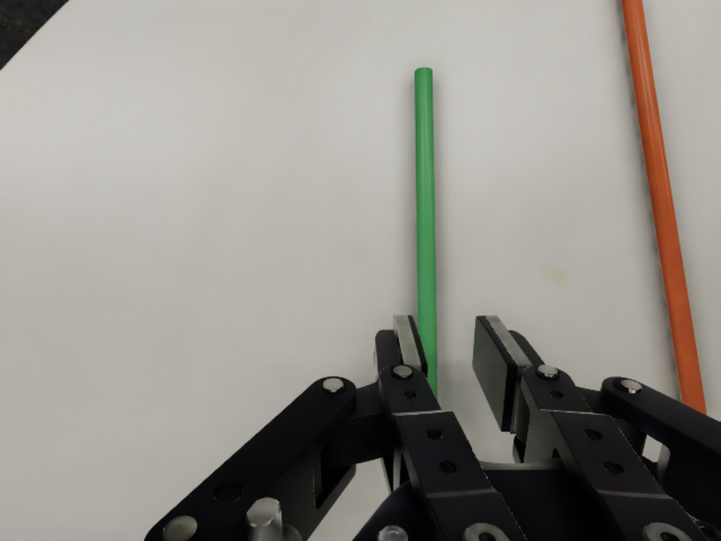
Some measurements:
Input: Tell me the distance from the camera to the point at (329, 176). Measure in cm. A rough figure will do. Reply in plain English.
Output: 21 centimetres from the camera.
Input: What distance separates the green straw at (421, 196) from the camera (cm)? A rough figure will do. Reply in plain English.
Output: Around 20 centimetres.
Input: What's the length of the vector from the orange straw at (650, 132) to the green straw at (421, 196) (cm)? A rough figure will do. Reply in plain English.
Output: They're about 10 centimetres apart.
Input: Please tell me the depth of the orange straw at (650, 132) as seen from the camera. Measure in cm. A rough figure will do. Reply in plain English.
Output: Roughly 20 centimetres from the viewpoint.
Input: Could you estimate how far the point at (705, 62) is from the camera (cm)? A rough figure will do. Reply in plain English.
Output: Roughly 21 centimetres from the viewpoint.
